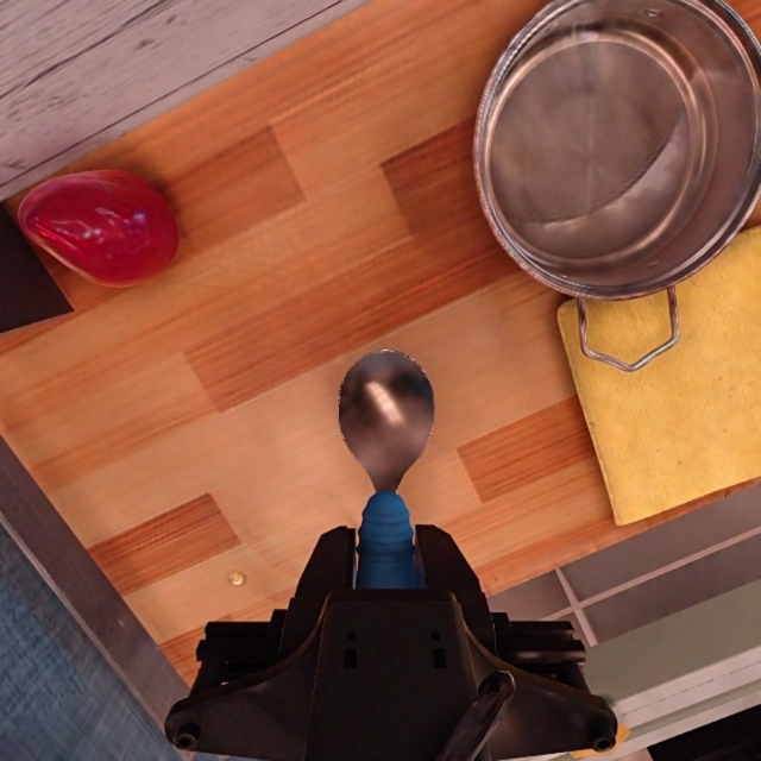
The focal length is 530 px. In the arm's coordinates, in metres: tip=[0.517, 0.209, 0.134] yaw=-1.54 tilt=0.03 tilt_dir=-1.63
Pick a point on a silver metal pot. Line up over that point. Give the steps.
Silver metal pot: at (633, 188)
Going straight down, the gripper lands at: (381, 480)
Gap right in the picture ≈ 0.096 m
Gap up in the picture ≈ 0.122 m
Picture right, in the arm's axes = (cos(yaw), sin(yaw)) = (cos(-1.54), sin(-1.54)) = (0.031, -1.000)
Picture up, in the arm's axes = (-sin(yaw), cos(yaw)) = (1.000, 0.031)
Move = gap right × picture right + gap up × picture up = 0.096 × (0.031, -1.000) + 0.122 × (1.000, 0.031) = (0.125, -0.092) m
Target = tip + move = (0.517, 0.209) + (0.125, -0.092) = (0.642, 0.117) m
Length of the move = √(0.125² + (-0.092)²) = 0.155 m
Lined up to begin with (within 0.02 m)? 0.155 ≥ 0.02, so no
